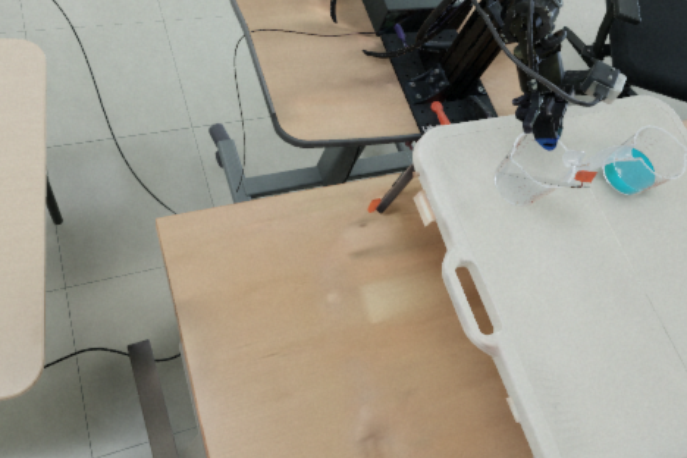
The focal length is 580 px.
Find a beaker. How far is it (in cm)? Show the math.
Location: (665, 157)
Edge pixels: (625, 140), (652, 187)
Size in pixels = sqrt((652 - 625)**2 + (187 - 140)**2) = 54 px
True size ~ 8.2 cm
Distance from the camera = focal length * true size / size in pixels = 580 * 8.2 / 54 = 88.1 cm
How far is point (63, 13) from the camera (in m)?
1.98
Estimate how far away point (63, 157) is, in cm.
176.2
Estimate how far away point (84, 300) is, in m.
1.60
